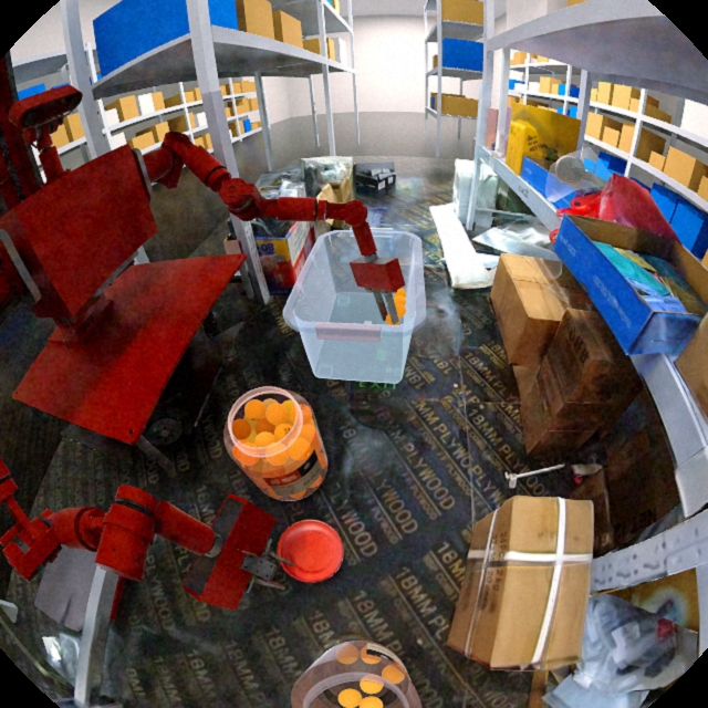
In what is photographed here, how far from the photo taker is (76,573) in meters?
0.381

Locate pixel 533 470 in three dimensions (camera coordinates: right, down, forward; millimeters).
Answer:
(403, 262, 599)

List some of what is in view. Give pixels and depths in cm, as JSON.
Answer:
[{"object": "stacked carton", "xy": [573, 417], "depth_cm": 49.6}, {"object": "white bags", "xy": [604, 611], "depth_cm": 28.9}, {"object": "strapped brown carton", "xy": [513, 630], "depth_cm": 25.6}]

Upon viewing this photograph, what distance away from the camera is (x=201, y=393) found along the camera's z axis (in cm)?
64.4

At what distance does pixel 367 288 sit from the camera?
2.763ft

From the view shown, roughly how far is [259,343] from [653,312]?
91.2 centimetres

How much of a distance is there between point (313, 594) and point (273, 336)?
0.702 metres

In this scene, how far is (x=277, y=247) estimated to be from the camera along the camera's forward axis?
924mm

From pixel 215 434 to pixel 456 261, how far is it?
95.7cm

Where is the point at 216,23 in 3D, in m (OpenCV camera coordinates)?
(-0.402, -0.965, 0.495)

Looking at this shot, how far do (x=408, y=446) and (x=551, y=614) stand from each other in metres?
0.460

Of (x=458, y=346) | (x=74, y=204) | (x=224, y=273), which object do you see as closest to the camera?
(x=74, y=204)

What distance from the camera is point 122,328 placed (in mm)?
614

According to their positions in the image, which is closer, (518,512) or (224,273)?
(518,512)

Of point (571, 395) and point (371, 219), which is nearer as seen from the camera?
point (571, 395)

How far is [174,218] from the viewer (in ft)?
6.079

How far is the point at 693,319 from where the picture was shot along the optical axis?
0.211 m

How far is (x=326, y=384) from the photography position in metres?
0.803
